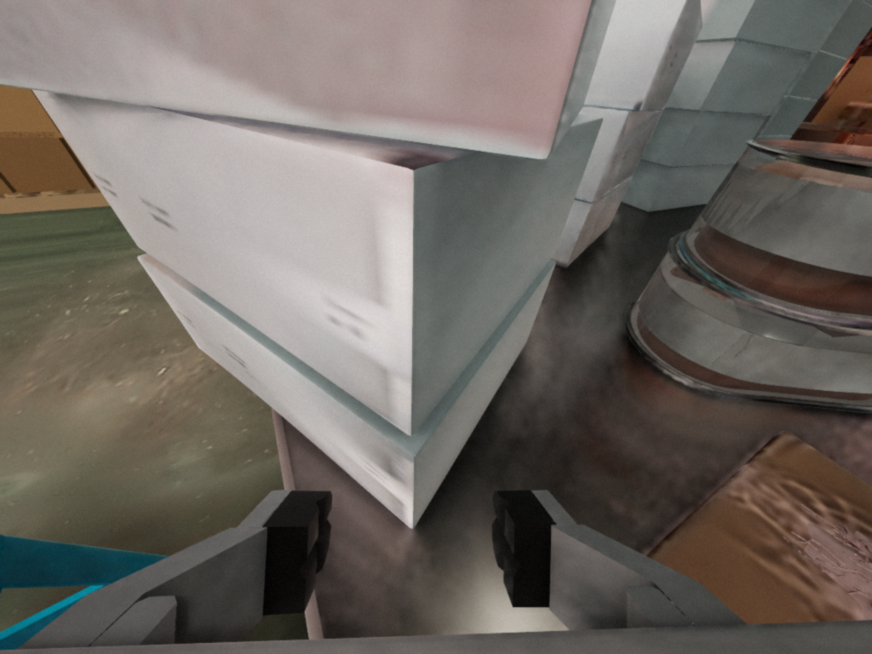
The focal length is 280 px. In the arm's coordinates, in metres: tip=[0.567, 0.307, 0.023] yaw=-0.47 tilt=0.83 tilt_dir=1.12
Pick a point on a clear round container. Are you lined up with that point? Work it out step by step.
Clear round container: pixel (804, 362)
Spot straight below the gripper: (412, 553)
Error right in the image ≈ 0.206 m
Error up in the image ≈ 0.072 m
Image right, in the arm's axes = (cos(yaw), sin(yaw)) = (cos(-0.47), sin(-0.47)) = (0.892, -0.453)
Image up, in the arm's axes = (-sin(yaw), cos(yaw)) = (0.453, 0.892)
Move = error right × image right + error up × image up = 0.206 × (0.892, -0.453) + 0.072 × (0.453, 0.892) = (0.216, -0.029) m
Goal = tip + move = (0.567, 0.307) + (0.216, -0.029) = (0.783, 0.278) m
Distance to move = √(0.216² + (-0.029)²) = 0.218 m
Lined up (within 0.02 m)? 0.218 ≥ 0.02, so no
